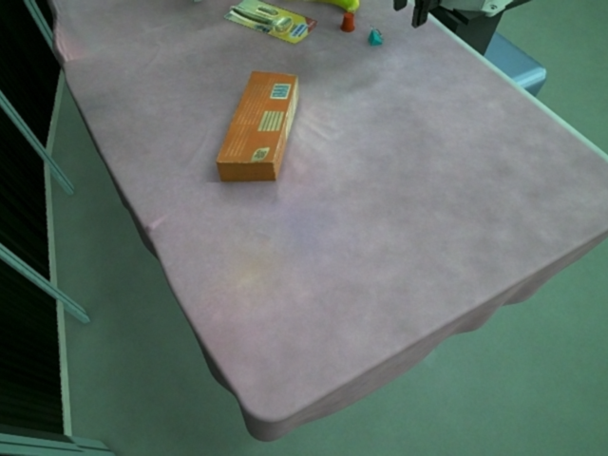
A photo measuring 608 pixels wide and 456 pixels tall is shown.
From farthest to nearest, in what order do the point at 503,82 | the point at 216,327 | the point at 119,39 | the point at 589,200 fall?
the point at 119,39 → the point at 503,82 → the point at 589,200 → the point at 216,327

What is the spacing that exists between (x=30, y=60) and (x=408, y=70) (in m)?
1.326

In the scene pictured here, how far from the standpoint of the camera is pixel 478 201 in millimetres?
633

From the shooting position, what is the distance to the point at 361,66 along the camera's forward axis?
0.799 m

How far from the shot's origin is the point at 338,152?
680mm

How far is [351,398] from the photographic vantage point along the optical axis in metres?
0.588

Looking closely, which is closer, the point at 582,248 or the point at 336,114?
the point at 582,248

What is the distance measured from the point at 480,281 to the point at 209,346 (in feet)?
1.224

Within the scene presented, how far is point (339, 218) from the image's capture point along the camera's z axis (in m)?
0.611

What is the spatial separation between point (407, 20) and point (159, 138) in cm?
59.0

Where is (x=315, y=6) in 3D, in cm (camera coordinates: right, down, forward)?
(2.5, -49.9, 90.7)

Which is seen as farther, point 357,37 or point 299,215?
point 357,37

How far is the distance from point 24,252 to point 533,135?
1.190 metres

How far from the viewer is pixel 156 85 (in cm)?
76.1

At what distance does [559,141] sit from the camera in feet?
2.306

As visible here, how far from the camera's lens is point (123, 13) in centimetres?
88.3

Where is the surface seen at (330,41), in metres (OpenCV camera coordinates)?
(0.053, -0.388, 0.840)
